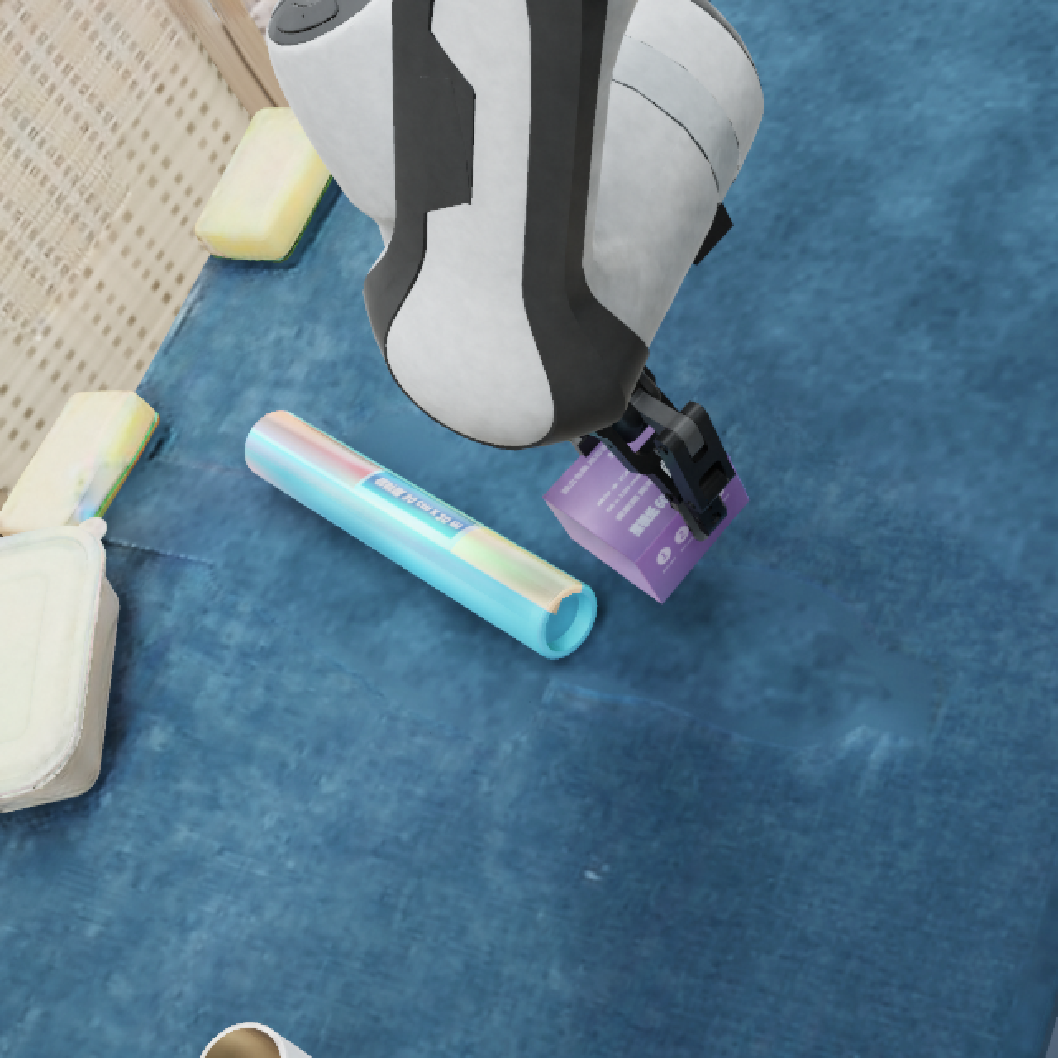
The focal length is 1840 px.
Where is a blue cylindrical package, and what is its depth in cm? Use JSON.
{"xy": [511, 571], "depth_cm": 98.0}
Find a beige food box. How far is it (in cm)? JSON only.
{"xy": [93, 716], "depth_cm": 108.4}
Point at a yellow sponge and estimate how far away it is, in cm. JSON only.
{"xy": [283, 204], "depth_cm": 127.3}
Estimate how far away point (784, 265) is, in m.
1.084
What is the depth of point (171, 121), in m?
1.679
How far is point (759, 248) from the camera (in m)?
1.100
